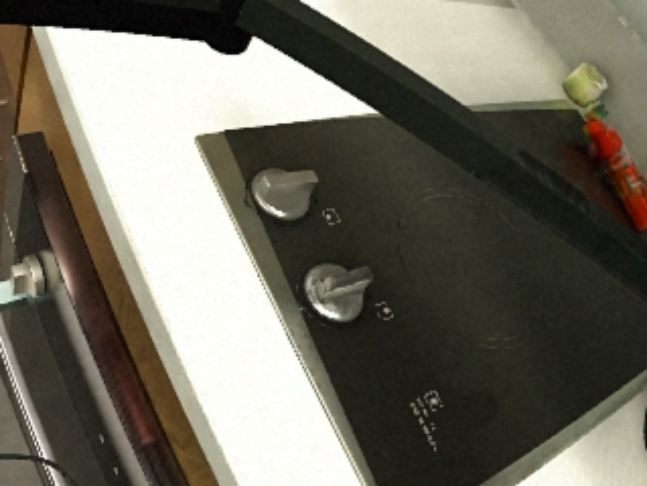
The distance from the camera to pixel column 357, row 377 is 40.3 cm.
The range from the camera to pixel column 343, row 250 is 45.3 cm.
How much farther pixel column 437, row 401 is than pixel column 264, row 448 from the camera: 6.3 cm.
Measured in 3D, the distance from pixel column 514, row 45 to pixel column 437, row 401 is 50.3 cm.
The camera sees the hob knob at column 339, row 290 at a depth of 40.9 cm.
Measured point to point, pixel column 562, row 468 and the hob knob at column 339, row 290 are 21.5 cm apart.
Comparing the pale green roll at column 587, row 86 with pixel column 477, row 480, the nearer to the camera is pixel column 477, row 480.
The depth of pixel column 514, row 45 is 75.5 cm.
